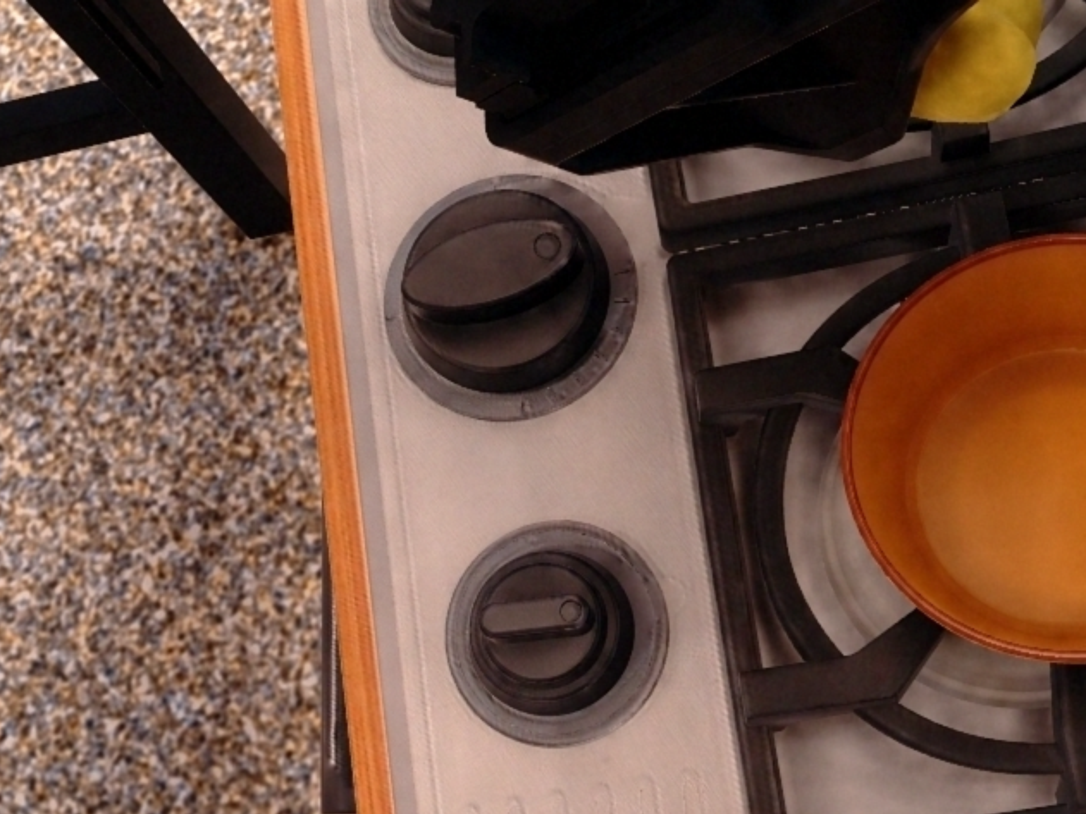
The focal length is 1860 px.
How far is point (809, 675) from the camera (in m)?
0.370
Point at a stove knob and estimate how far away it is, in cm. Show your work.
Location: (512, 308)
Endpoints: (401, 291), (610, 291)
Span in pixels = 610 − 401 = 209 px
Actual span ≈ 4.7 cm
Distance from the camera = focal length × actual span ÷ span in pixels = 1860 × 4.7 ÷ 209 = 41.8 cm
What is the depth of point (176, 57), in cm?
87.2
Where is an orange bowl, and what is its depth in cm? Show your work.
Location: (974, 462)
Endpoints: (1078, 232), (1078, 663)
Span in pixels = 663 − 232 = 431 px
Actual span ≈ 8.2 cm
Distance from the camera = focal length × actual span ÷ span in pixels = 1860 × 8.2 ÷ 431 = 35.4 cm
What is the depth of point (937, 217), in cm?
39.7
